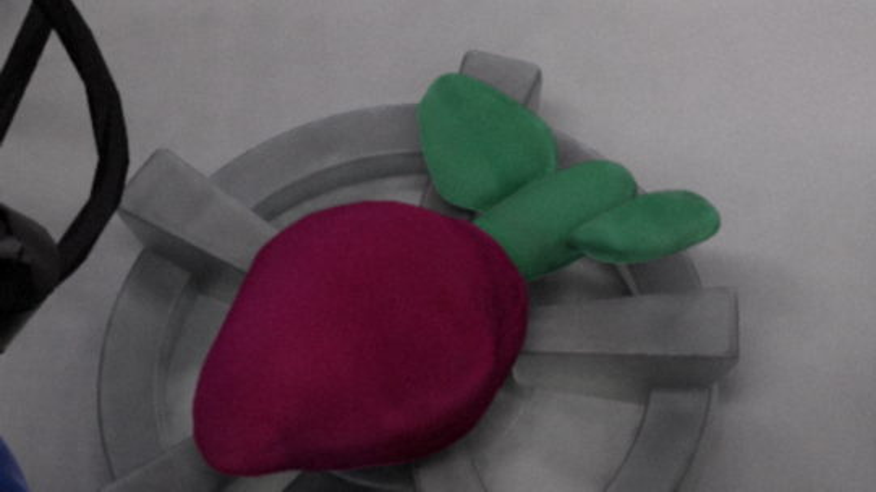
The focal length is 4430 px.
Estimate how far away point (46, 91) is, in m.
0.991
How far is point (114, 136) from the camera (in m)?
0.782
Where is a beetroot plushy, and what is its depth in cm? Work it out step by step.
Location: (326, 379)
Endpoints: (352, 202), (502, 386)
Size in pixels = sqrt((502 - 352)^2 + (386 - 202)^2) = 237 px
Real size ≈ 4.9 cm
Distance from the camera = focal length * real size / size in pixels = 4430 * 4.9 / 237 = 91.6 cm
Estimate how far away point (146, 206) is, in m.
0.943
